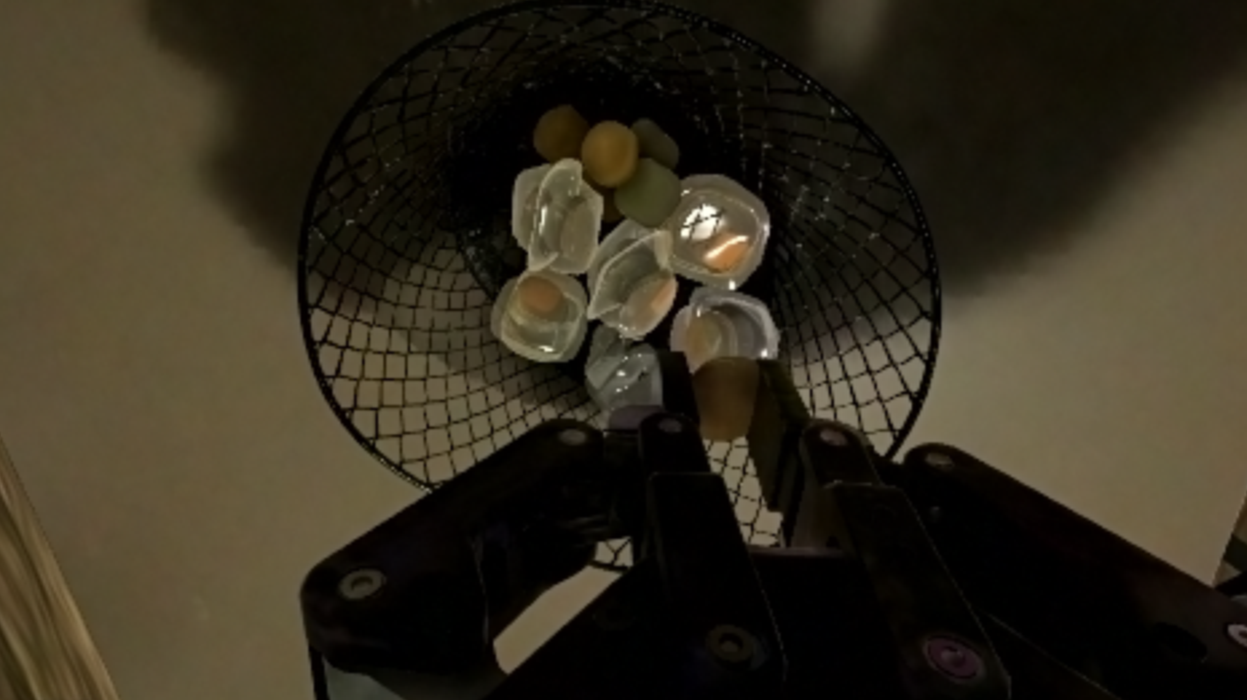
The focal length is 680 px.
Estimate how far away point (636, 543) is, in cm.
13.2
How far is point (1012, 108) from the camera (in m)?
0.28
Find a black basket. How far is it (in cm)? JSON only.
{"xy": [559, 87], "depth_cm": 27.2}
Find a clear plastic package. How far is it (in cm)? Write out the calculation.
Location: (564, 199)
Opposite edges: (557, 164), (557, 270)
Size in the image = 270 - 164 = 106 px
True size ≈ 4.1 cm
Distance from the camera = focal length · true size / size in the image = 680 · 4.1 / 106 = 26.3 cm
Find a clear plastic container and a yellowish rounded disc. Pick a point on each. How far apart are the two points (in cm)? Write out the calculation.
Clear plastic container: at (714, 242), depth ≈ 26.5 cm
Yellowish rounded disc: at (615, 154), depth ≈ 26.7 cm
Offset in the image plane ≈ 5.2 cm
Depth offset = 26.7 - 26.5 = 0.2 cm
Distance = √(offset in the image plane² + depth offset²) = √(5.2² + 0.2²) = 5.2 cm
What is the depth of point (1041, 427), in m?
0.34
